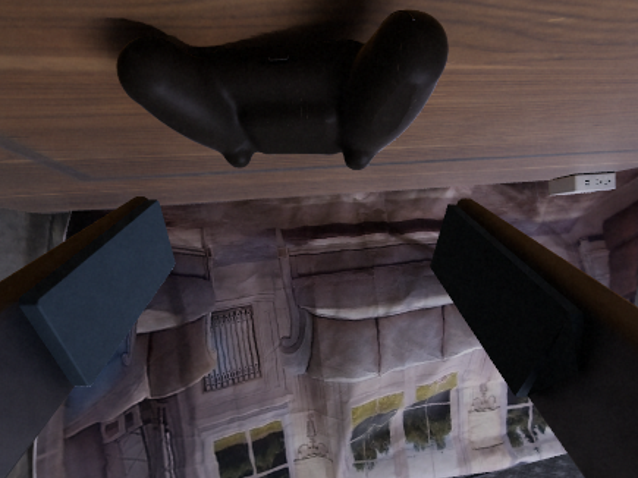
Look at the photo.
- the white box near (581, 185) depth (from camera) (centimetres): 86.2
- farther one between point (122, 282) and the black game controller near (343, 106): black game controller near (343, 106)
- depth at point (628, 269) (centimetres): 100.6
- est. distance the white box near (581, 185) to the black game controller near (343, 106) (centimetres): 97.2
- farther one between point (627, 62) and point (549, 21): point (627, 62)
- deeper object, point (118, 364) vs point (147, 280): point (118, 364)
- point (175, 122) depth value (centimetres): 16.7
